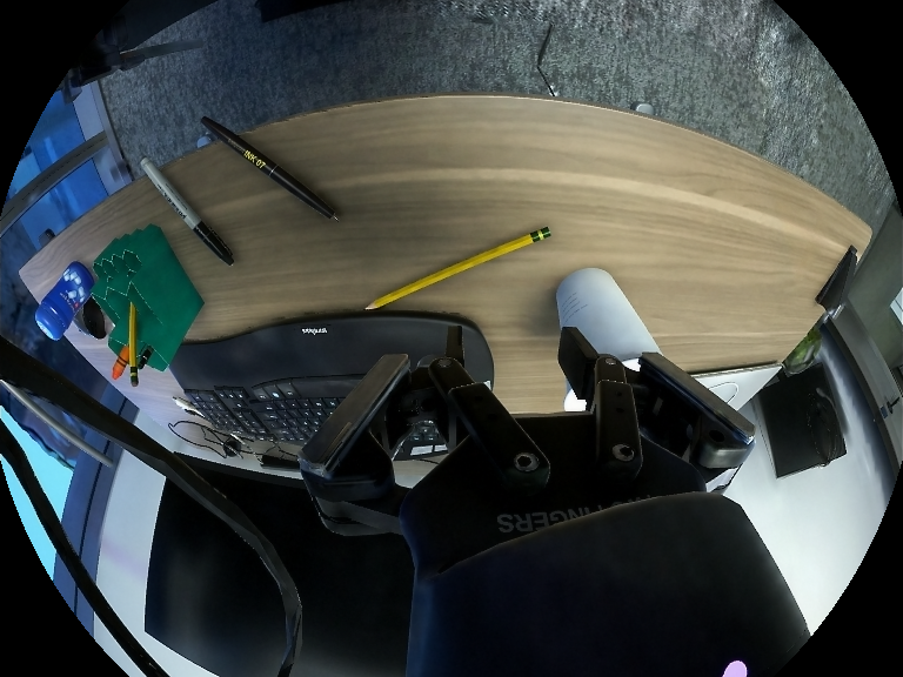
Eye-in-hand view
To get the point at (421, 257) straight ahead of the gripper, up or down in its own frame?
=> up
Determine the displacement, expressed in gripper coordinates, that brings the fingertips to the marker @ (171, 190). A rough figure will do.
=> left 26 cm, then up 11 cm, then forward 5 cm
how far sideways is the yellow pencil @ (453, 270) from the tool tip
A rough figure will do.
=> left 3 cm
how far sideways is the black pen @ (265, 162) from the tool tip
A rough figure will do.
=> left 16 cm
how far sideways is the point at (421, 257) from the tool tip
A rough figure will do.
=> left 6 cm
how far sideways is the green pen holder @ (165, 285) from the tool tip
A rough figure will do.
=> left 31 cm
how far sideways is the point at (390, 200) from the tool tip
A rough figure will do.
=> left 8 cm
